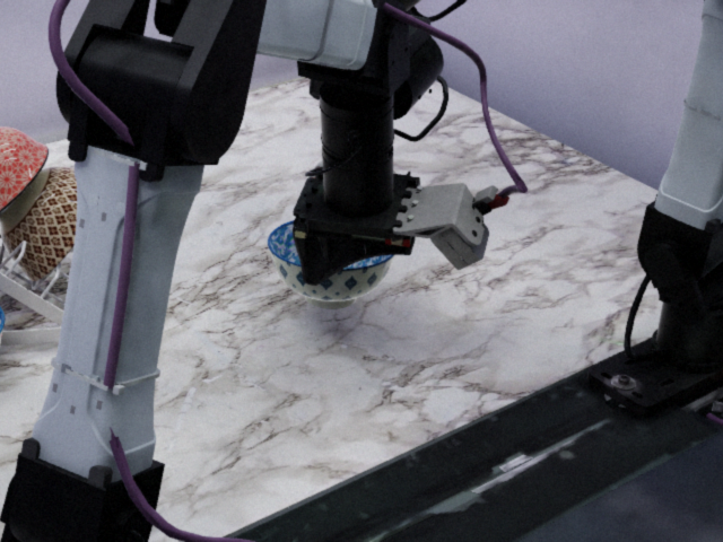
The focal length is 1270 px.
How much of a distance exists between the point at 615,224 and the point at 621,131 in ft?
0.68

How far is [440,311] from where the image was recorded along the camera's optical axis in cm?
123.4

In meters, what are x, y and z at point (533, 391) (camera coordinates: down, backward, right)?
(0.106, -1.126, 0.152)

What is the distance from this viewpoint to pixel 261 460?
3.380 ft

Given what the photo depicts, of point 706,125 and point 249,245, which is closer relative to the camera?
point 706,125

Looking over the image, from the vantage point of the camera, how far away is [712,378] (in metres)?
1.13

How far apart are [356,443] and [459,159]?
561 mm

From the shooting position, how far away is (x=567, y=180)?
4.887ft

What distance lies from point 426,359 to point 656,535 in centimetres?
28.1

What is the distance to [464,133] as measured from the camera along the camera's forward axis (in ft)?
5.22

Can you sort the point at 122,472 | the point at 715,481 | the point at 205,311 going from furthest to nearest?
the point at 205,311
the point at 715,481
the point at 122,472

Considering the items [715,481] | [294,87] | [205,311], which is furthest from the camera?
[294,87]

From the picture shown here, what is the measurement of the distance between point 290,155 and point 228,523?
649 mm

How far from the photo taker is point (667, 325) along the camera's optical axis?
1125 millimetres

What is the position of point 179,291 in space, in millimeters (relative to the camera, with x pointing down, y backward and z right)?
(21, -1247, -179)

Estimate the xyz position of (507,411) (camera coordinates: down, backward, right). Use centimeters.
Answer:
(12.1, -109.6, 12.6)

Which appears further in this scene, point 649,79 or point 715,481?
point 649,79

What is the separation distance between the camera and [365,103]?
37.94 inches

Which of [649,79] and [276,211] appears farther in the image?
[649,79]

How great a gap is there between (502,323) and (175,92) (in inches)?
23.31

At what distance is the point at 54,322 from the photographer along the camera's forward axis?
1.15 metres

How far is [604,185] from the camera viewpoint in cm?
148.0

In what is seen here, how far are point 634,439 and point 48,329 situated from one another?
524mm
